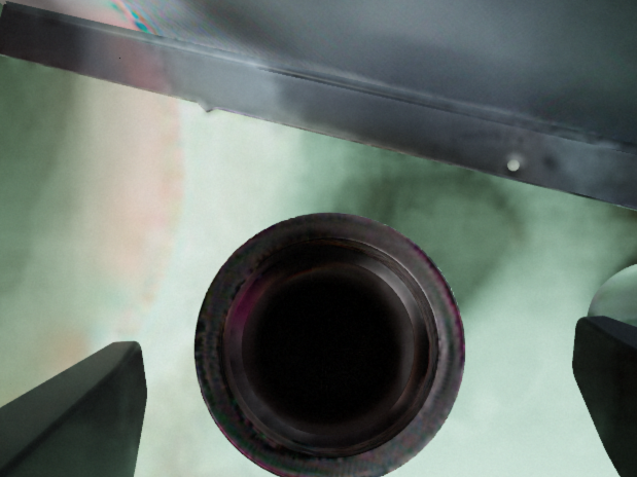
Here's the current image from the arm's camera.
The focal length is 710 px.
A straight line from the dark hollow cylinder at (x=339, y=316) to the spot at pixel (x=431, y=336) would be 68 mm long.
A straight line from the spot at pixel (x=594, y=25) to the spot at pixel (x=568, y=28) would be 6 mm long.
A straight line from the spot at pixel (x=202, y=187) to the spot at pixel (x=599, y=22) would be 129 mm long.
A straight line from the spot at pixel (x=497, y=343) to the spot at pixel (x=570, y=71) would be 87 mm long.
